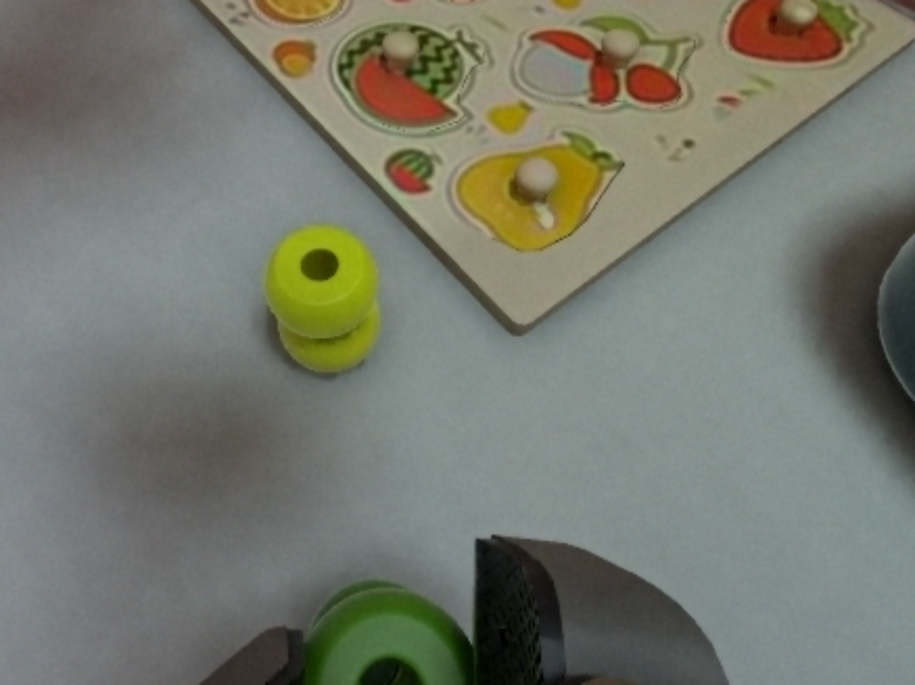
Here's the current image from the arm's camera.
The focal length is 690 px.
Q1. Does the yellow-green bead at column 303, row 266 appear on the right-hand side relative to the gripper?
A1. no

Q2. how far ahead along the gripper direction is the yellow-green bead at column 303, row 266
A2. 7.1 cm

